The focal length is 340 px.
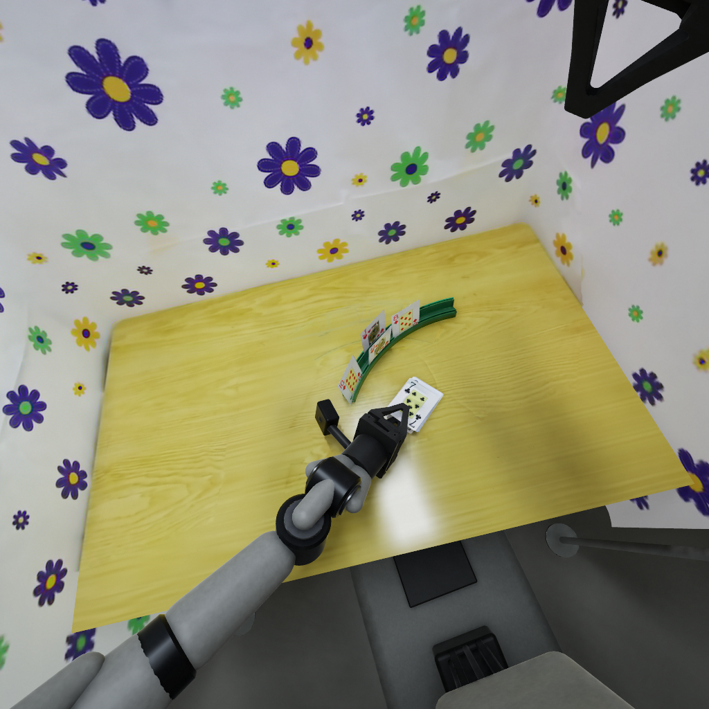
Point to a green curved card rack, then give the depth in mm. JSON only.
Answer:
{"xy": [442, 307], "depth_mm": 687}

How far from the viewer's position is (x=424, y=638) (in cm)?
90.9

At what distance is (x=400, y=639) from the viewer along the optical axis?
0.914 metres

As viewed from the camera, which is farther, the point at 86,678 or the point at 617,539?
the point at 617,539

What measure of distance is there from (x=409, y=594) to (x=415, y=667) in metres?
0.158

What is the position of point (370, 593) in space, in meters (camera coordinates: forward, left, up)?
(0.967, -0.044, -0.669)

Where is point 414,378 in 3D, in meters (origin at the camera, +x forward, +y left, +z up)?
(0.650, -0.113, -0.045)

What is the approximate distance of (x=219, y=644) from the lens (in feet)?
1.050

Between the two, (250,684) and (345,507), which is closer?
(345,507)

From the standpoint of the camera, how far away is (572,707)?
11.46 inches

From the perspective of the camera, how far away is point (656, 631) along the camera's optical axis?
1.007 metres

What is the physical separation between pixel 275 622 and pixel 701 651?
125.0cm

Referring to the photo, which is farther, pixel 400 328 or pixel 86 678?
pixel 400 328

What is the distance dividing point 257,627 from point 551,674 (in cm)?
109.1

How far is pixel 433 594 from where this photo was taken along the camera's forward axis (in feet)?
3.093

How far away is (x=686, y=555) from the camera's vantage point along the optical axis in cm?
62.6

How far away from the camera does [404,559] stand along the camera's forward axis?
38.82 inches

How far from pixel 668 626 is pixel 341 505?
1.269 meters
